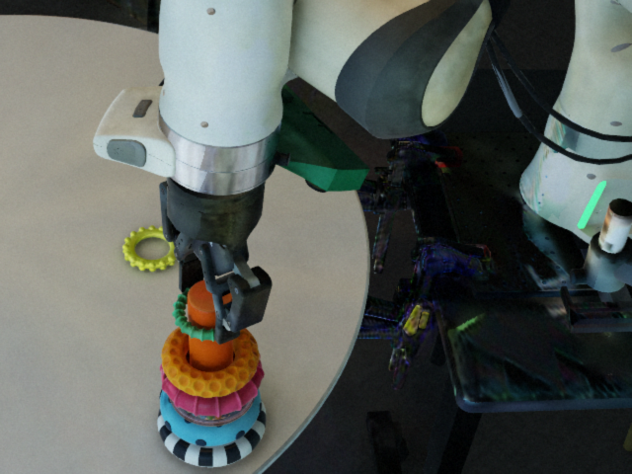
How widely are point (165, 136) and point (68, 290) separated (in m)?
0.454

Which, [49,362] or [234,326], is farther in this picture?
[49,362]

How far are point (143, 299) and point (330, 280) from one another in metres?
0.213

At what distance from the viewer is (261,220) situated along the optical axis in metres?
1.192

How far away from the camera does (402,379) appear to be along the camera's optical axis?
1.350m

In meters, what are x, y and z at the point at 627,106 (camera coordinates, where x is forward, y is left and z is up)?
(1.110, -0.353, 0.148)

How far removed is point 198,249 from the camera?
2.553ft

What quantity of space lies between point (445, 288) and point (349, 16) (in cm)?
61.4

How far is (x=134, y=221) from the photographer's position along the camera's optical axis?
117.4 cm

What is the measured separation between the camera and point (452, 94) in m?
0.655

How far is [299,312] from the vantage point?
1.093 m

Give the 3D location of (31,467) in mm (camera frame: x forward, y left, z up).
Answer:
(928, 270, -218)

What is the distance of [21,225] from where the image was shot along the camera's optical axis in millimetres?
1154

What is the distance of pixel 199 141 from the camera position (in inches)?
26.36

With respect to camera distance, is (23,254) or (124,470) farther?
(23,254)

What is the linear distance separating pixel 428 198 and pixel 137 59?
46.3 cm

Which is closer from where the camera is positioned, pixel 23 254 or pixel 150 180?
pixel 23 254
